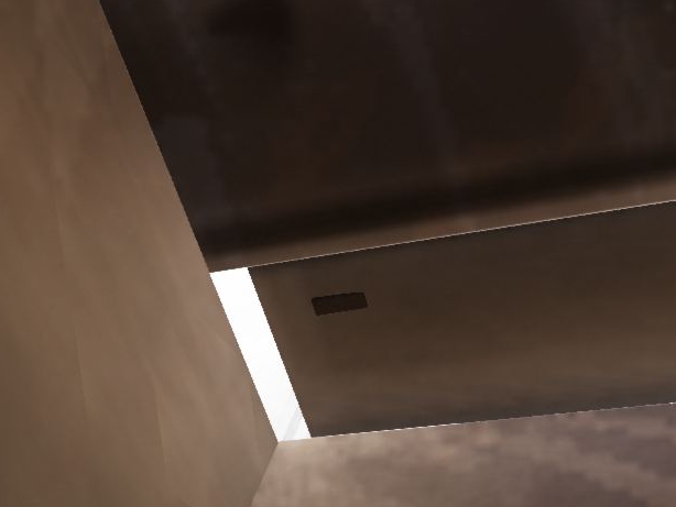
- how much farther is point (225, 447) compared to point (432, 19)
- About 1.5 inches.
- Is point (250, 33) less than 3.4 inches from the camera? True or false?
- False.
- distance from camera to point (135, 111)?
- About 8.6 inches.
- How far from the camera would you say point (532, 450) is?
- About 8.7 inches.
